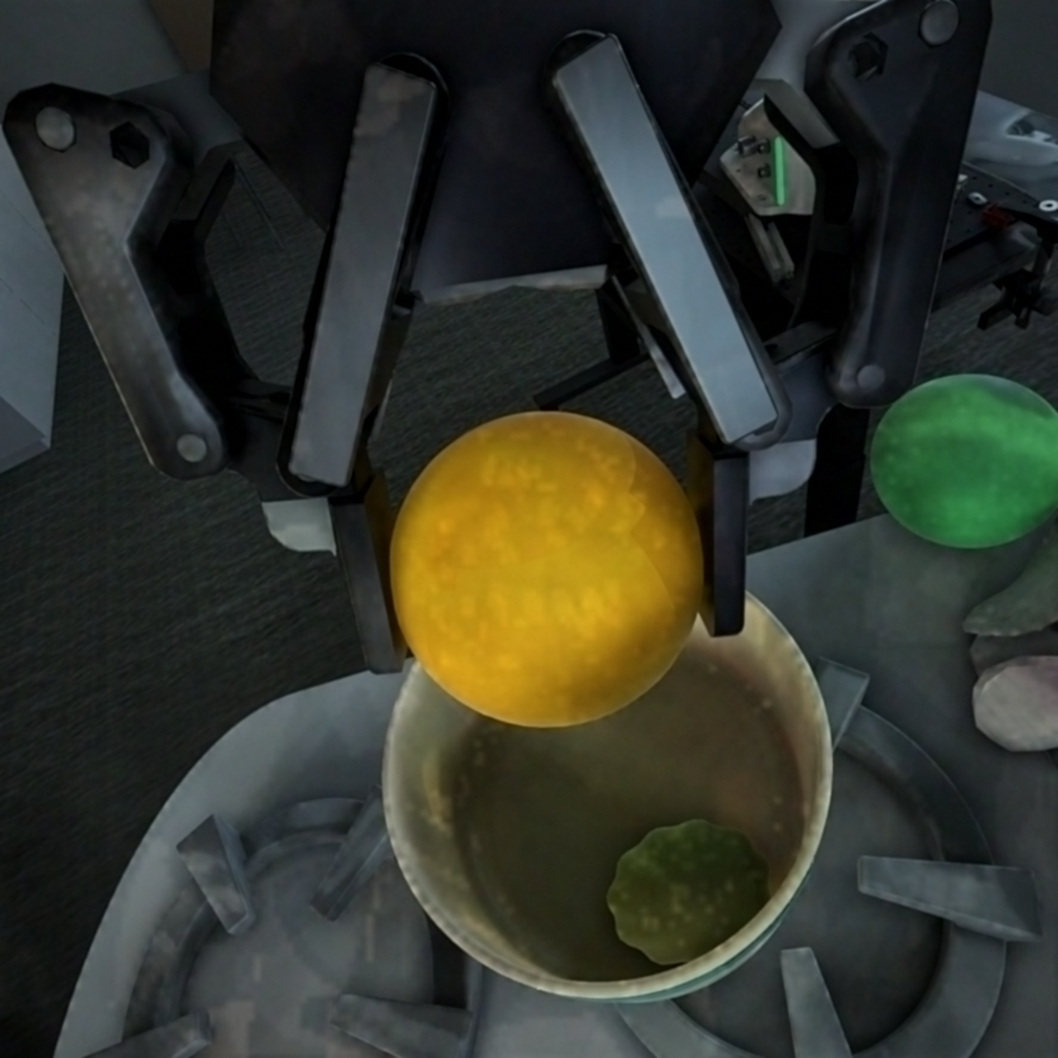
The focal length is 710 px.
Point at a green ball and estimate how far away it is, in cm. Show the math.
Location: (949, 468)
Edges: (964, 374), (964, 548)
Apparent size = 548 - 374 = 174 px
Physical size ≈ 6.5 cm
Distance = focal length · physical size / apparent size = 710 · 6.5 / 174 = 26.5 cm
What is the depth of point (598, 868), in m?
0.23
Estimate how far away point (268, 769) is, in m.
0.31
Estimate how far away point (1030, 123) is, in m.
0.92
